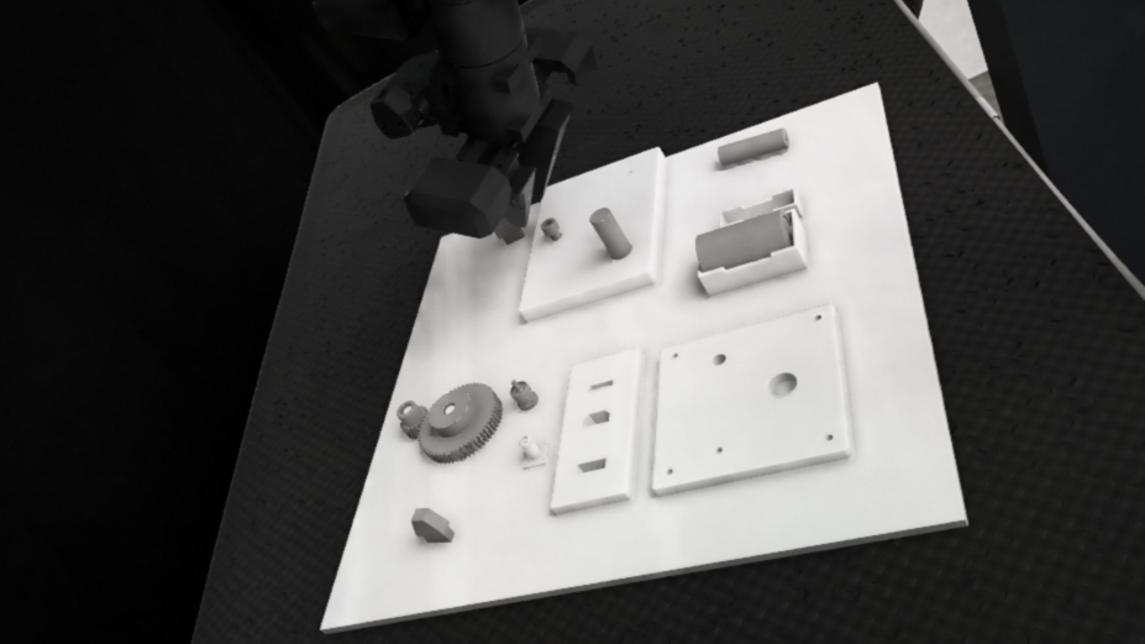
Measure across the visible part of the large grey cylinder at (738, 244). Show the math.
Actual span ≈ 6.2 cm
Edge pixels: (698, 257), (792, 227)
Apparent span = √((792 - 698)² + (257 - 227)²) = 99 px
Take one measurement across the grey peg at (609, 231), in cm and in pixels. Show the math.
Actual span ≈ 4.0 cm
Edge pixels: (596, 210), (624, 257)
Apparent span = √((624 - 596)² + (257 - 210)²) = 55 px
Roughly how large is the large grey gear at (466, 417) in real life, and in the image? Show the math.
Actual span ≈ 6.2 cm
Edge pixels: (428, 456), (493, 390)
Apparent span = √((493 - 428)² + (456 - 390)²) = 93 px
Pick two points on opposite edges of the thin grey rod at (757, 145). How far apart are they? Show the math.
Actual span ≈ 5.2 cm
Edge pixels: (719, 157), (788, 137)
Apparent span = √((788 - 719)² + (157 - 137)²) = 72 px
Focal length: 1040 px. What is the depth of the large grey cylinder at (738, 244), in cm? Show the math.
Depth = focal length · actual span / apparent span = 1040 · 6.2 / 99 = 65.1 cm
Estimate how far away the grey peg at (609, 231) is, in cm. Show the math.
Depth = focal length · actual span / apparent span = 1040 · 4.0 / 55 = 75.6 cm
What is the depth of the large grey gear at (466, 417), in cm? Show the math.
Depth = focal length · actual span / apparent span = 1040 · 6.2 / 93 = 69.3 cm
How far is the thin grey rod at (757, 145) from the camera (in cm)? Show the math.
Depth = focal length · actual span / apparent span = 1040 · 5.2 / 72 = 75.1 cm
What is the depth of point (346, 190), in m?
1.115
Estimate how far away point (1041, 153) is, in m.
0.958
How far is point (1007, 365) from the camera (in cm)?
53.7
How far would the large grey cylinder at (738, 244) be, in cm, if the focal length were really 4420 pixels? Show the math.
Depth = focal length · actual span / apparent span = 4420 · 6.2 / 99 = 276.8 cm
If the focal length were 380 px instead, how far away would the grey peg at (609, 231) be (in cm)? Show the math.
Depth = focal length · actual span / apparent span = 380 · 4.0 / 55 = 27.6 cm
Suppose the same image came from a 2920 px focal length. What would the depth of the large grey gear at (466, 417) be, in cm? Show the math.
Depth = focal length · actual span / apparent span = 2920 · 6.2 / 93 = 194.7 cm
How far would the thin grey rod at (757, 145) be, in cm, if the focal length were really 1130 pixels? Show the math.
Depth = focal length · actual span / apparent span = 1130 · 5.2 / 72 = 81.6 cm
